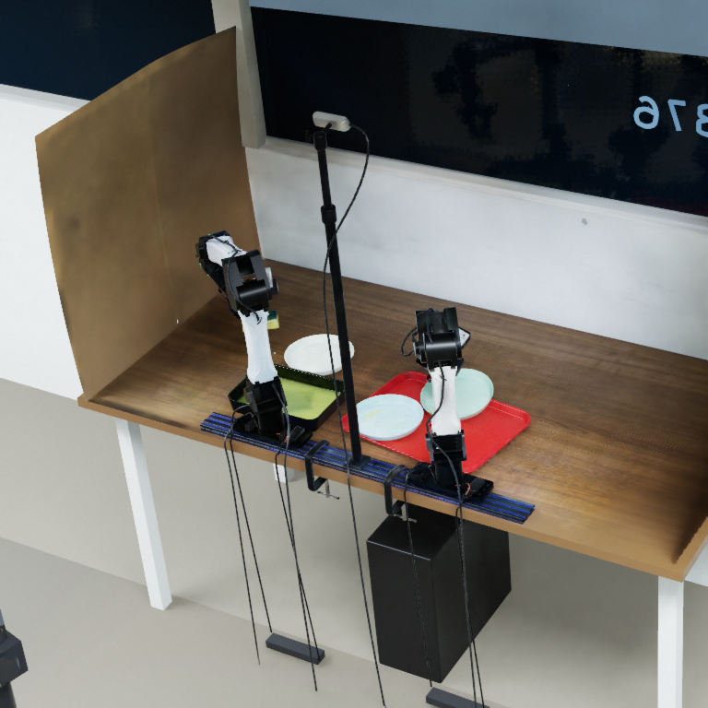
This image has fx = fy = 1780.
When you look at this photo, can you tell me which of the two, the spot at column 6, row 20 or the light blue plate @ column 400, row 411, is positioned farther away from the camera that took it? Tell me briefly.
The spot at column 6, row 20 is the farther one.
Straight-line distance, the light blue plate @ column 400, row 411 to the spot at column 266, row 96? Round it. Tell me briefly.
It comes to 1.0 m.
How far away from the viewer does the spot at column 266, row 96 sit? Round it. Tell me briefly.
Estimated at 4.9 m.
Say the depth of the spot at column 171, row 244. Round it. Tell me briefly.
Depth: 4.8 m.
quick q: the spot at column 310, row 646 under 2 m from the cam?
Nope
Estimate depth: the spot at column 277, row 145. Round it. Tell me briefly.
Close to 5.0 m.
